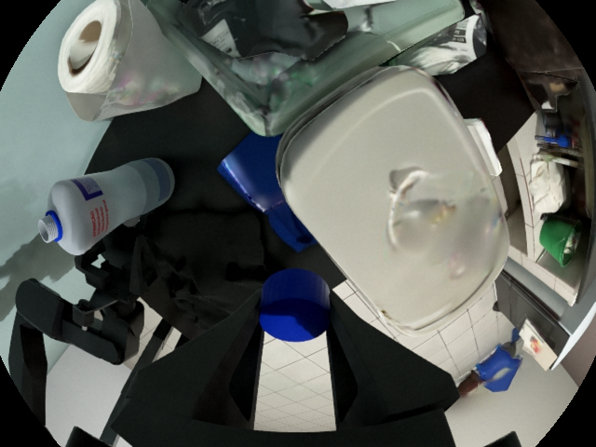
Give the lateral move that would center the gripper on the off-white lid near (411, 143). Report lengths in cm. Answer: 7.9 centimeters to the right
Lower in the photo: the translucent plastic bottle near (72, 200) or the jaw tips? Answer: the jaw tips
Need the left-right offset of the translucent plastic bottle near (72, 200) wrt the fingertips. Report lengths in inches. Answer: 8.4 inches to the left
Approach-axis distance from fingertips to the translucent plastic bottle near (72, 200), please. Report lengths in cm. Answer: 4.7 centimeters
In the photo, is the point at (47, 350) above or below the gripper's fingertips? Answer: below
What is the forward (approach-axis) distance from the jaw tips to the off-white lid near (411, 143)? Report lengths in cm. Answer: 6.0 centimeters
